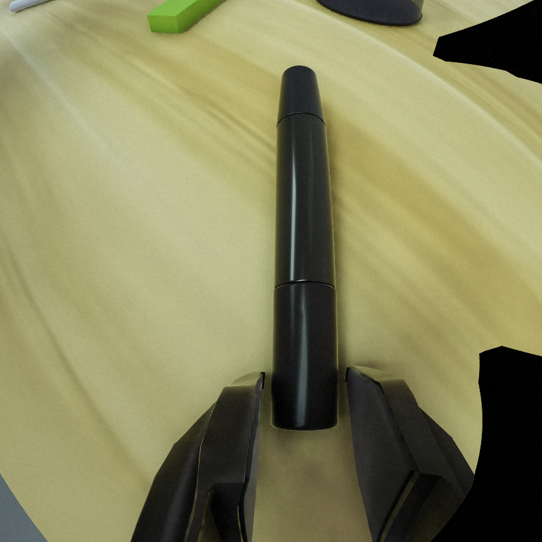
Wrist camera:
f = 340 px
Of the two, the point at (x=124, y=474) and the green block near (x=185, y=15), which is closest to the camera?
=> point at (x=124, y=474)
am i right that the point at (x=6, y=474) is further from camera than the point at (x=61, y=92)
(Y/N)
=> N
Quick one: depth of the black marker pen near (x=315, y=226) in mm? Leave out the unit.
=> 94
Estimate the camera's range to the point at (x=296, y=454). In mm, please. Leave out the unit.
=> 93
What distance is there between the black marker pen near (x=315, y=226) and the point at (x=402, y=338) in mm? Leave out the unit.
=> 48
How far off is the point at (x=460, y=192) from whoever took this picture in mm? Leave out the unit.
=> 128
Guess how far the point at (x=501, y=212) is from the lens. In mm, please. Leave out the unit.
=> 125
